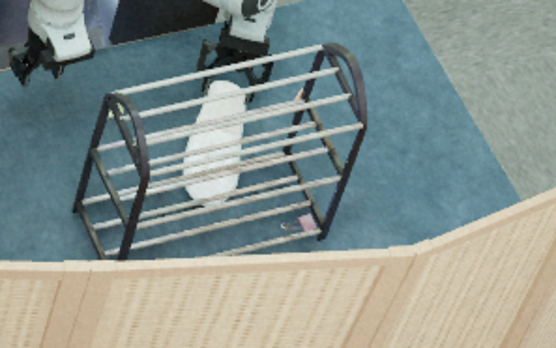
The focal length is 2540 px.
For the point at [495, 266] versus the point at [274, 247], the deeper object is the point at [274, 247].
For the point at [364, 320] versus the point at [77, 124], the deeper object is the point at [77, 124].
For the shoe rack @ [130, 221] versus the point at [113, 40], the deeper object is the point at [113, 40].
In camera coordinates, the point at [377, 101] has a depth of 4.83 meters.
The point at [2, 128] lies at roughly 4.61 meters from the camera.
